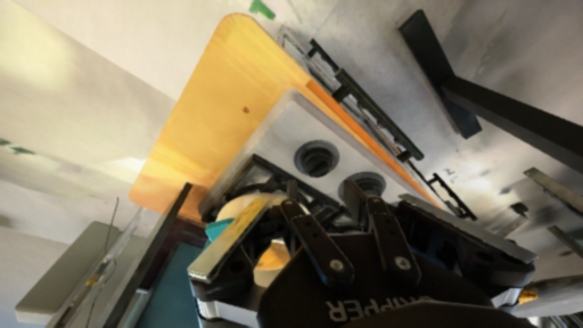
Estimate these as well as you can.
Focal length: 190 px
State how much farther from the camera pixel x=47, y=35 is than pixel x=150, y=269.
[1] 82.6cm
[2] 38.3cm
-> [2]
State how much farther from the camera pixel x=411, y=112 is than the stove knob at x=318, y=165.
[1] 120.1cm
[2] 61.6cm
-> [2]
State how much farther from the camera pixel x=545, y=140 is than pixel x=269, y=196.
[1] 33.7cm
[2] 21.2cm
[3] 13.3cm
[4] 53.6cm
-> [2]
State how much farther from the camera pixel x=178, y=46 is than pixel x=276, y=88.
[1] 82.1cm
[2] 46.6cm
-> [2]
Give an estimate of the distance between pixel x=269, y=196 and the stove knob at x=318, y=165.
[1] 3.3cm
[2] 1.0cm
[3] 1.8cm
[4] 6.1cm
-> [4]
How far off is pixel x=411, y=112 from pixel x=47, y=35?
[1] 134.1cm
[2] 40.1cm
[3] 73.4cm
-> [1]
